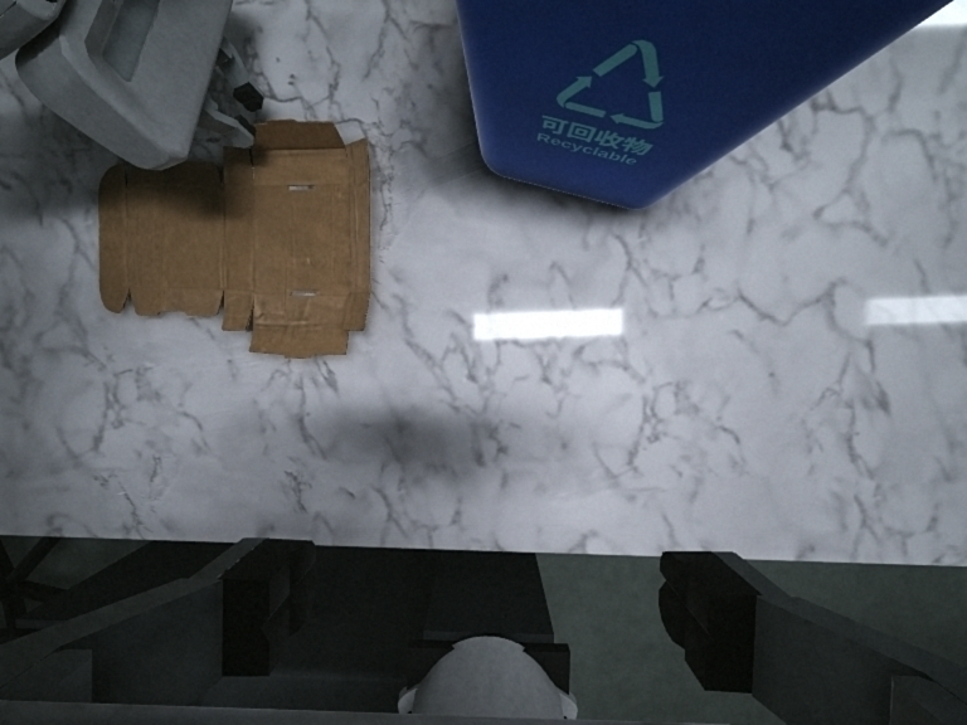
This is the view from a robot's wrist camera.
Input: From the wrist camera view, is the brown flattened cardboard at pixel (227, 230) on the gripper's left side? Answer yes or no.
Output: Yes
Input: How much must you move, and which ways, to put your fingers on the spot at pixel (737, 204) (m)?
Output: Right: 0.252 m, up: 0.200 m and forward: 0.286 m
Input: Compute the distance from the fingertips to the spot at pixel (683, 178). (Unit: m)
Output: 0.323 m
Input: Sideways move to line up with the spot at pixel (87, 112), please. (Unit: m)
Output: Left: 0.246 m
Input: How much reach is still needed along the approach axis to get level with the brown flattened cardboard (m)?
Output: 0.284 m
Input: To get the brown flattened cardboard straight ahead of the gripper, up or down in its camera view?
Output: Up
